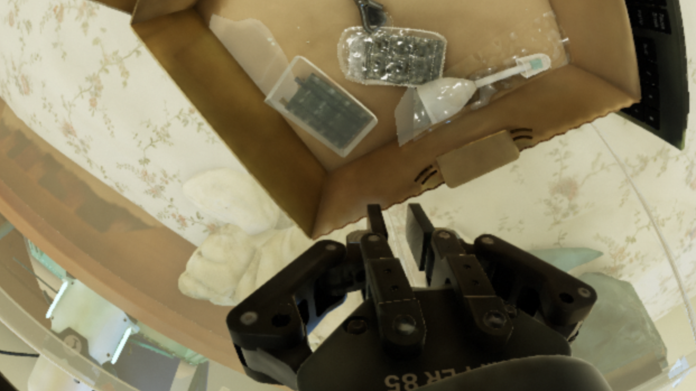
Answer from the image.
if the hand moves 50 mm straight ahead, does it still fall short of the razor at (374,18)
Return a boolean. true
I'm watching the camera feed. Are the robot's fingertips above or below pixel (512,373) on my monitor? above
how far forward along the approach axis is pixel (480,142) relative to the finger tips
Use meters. 0.03 m
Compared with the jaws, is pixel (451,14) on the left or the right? right
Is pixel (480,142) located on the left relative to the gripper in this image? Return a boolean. false
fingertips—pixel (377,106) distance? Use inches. 5 in
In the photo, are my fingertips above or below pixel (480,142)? below
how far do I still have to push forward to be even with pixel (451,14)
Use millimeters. 96 mm
